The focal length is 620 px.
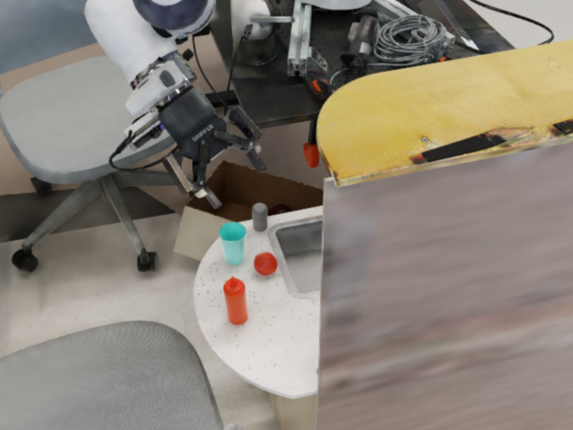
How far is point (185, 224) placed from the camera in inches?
70.35

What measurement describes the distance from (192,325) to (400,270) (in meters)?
1.030

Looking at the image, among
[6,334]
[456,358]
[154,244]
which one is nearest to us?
[456,358]

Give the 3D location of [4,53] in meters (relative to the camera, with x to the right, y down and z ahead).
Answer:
(-0.766, -0.440, 1.667)

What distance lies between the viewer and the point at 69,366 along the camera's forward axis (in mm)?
1053

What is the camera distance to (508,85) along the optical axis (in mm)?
743

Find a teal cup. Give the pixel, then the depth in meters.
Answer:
(235, 251), 1.073 meters

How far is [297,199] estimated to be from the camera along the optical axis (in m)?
1.904

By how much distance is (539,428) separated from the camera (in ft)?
4.104

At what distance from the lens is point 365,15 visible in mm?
1358

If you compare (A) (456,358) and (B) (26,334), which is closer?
(A) (456,358)

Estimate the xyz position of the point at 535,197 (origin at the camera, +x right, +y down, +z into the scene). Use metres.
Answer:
(0.283, -0.019, 0.739)

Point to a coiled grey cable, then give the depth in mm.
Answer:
(431, 28), 1299 mm

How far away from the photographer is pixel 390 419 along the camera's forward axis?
3.423ft

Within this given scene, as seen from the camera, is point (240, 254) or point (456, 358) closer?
point (456, 358)

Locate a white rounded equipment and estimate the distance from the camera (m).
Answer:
(247, 5), 1.195 m

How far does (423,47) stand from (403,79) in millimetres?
587

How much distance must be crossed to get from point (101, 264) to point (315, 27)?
0.944 meters

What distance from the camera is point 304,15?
1.375m

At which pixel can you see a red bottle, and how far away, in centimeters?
(237, 319), 99.3 centimeters

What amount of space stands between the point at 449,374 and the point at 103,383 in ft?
1.866
